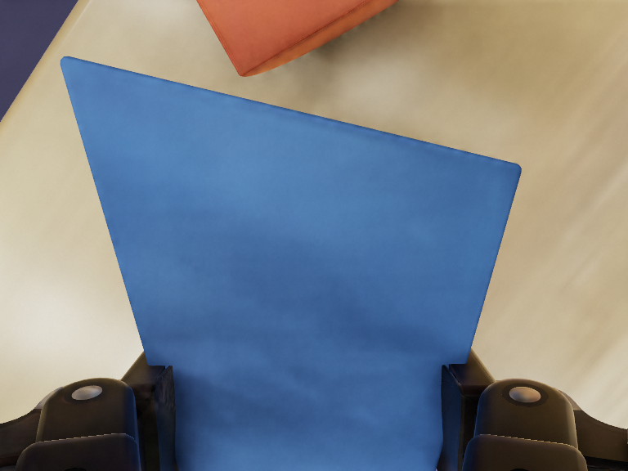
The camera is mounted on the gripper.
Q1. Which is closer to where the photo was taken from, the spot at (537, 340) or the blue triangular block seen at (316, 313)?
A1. The blue triangular block seen at (316, 313).

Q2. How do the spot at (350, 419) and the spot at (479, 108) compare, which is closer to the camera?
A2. The spot at (350, 419).

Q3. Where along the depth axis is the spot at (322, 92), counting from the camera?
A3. Around 205 millimeters.

